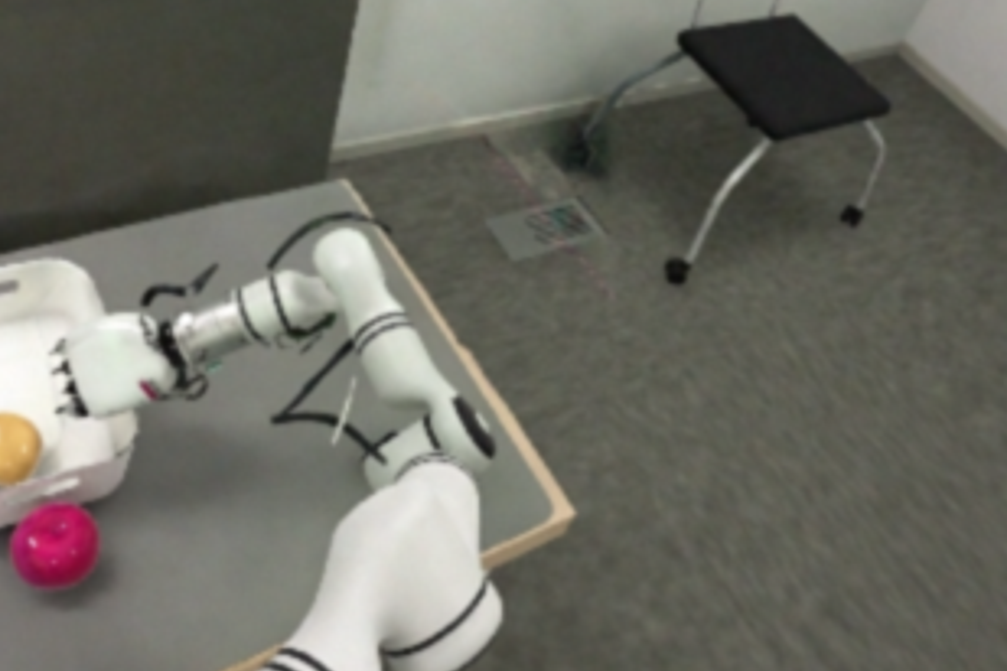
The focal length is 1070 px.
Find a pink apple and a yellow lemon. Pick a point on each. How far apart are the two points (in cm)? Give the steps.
Pink apple: pixel (37, 542), depth ≈ 101.4 cm
Yellow lemon: pixel (1, 444), depth ≈ 107.9 cm
Gap in the image plane ≈ 10.2 cm
Depth gap = 107.9 − 101.4 = 6.5 cm
Straight-line distance = √(gap in the image plane² + depth gap²) = √(10.2² + 6.5²) = 12.1 cm
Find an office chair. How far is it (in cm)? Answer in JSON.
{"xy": [744, 60], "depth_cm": 274.4}
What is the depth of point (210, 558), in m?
1.118
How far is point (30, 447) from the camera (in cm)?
109.6
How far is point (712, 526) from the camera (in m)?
2.263
